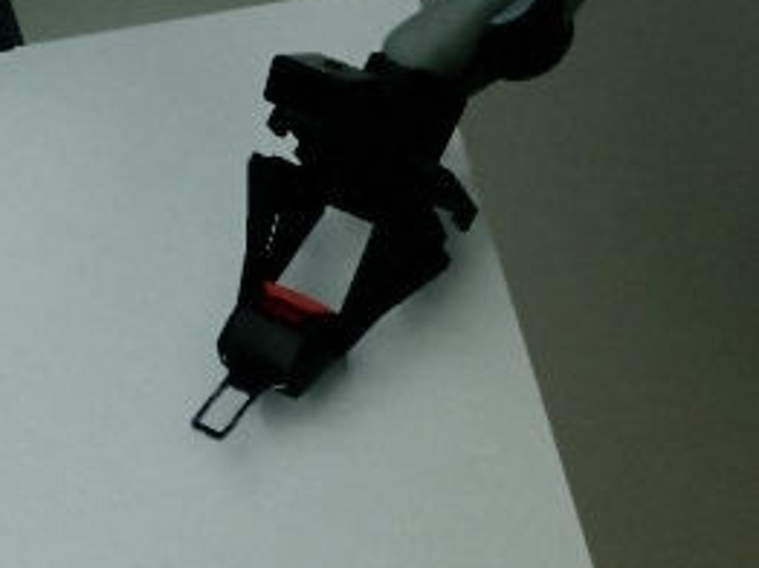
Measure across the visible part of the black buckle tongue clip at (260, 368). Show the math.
True size ≈ 4.8 cm
Edge pixels: (217, 347), (306, 391)
Size in pixels = √((306 − 217)² + (391 − 347)²) = 99 px
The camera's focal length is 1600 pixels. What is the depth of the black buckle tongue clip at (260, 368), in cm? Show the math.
Depth = focal length × true size ÷ size in pixels = 1600 × 4.8 ÷ 99 = 77.6 cm
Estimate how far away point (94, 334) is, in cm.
83.2
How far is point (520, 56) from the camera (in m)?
0.809
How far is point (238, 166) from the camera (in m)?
0.909
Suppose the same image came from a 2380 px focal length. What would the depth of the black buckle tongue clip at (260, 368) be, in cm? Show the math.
Depth = focal length × true size ÷ size in pixels = 2380 × 4.8 ÷ 99 = 115.4 cm
